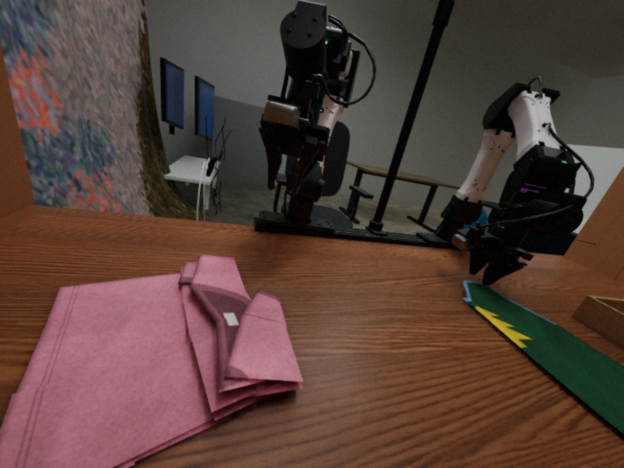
Camera-to-dark green rectangular slab at column 605, row 382 range in centimeters? Roughly is fine. Leave out the unit.
35
Camera distance of the spot at column 153, row 418 in centimeters? Roughly is fine. Leave out the unit.
20
Identify whichever of the spot at column 437, row 448 and the spot at column 337, row 277 lies farther from the camera.
spot at column 337, row 277
Between the spot at column 73, row 418 and the spot at column 473, row 228, which is at greater depth?
spot at column 473, row 228
checking depth order, the spot at column 559, row 343 or the spot at column 322, row 390 nearer the camera?
spot at column 322, row 390
Estimate the real-world distance between the dark green rectangular slab at column 605, row 382 and the spot at column 473, row 228. Report lengths in centimeters. Roughly is fine. Leave out the unit.
28
